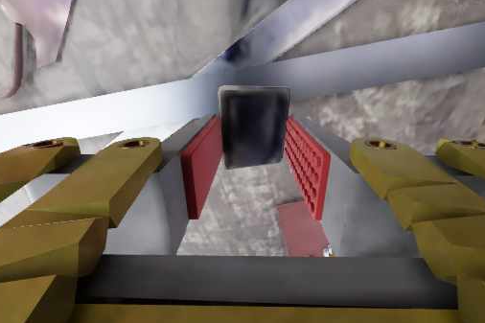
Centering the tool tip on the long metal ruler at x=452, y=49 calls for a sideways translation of 0.136 metres right.
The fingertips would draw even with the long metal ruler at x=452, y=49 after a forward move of 0.050 metres.
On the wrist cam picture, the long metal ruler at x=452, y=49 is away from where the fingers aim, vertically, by 0.047 metres up.
